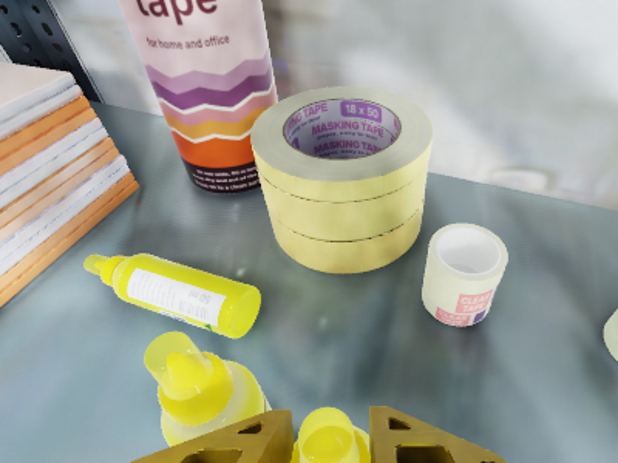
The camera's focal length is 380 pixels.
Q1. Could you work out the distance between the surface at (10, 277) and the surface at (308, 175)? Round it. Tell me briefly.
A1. 22 cm or so.

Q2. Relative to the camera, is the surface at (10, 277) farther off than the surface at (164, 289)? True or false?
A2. true

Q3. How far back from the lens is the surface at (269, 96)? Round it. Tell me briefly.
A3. About 32 cm.

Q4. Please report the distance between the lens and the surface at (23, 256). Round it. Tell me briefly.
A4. 30 cm.

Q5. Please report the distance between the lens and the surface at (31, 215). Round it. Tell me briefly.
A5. The surface at (31, 215) sits about 30 cm away.

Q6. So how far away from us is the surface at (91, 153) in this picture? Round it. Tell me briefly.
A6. Somewhere near 33 cm.

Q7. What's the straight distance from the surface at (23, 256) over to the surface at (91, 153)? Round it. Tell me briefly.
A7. Approximately 9 cm.

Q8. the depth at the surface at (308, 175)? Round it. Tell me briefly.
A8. It's 22 cm away.

